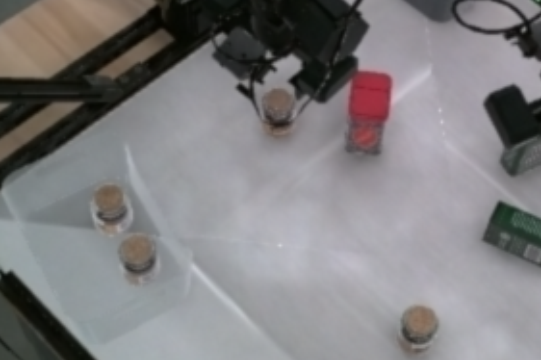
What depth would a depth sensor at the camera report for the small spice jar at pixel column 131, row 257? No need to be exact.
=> Maybe 1.1 metres.
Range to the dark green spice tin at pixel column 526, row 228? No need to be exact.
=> Around 1.2 metres.
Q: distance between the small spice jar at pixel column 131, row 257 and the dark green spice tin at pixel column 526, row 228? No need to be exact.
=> The distance is about 0.4 metres.
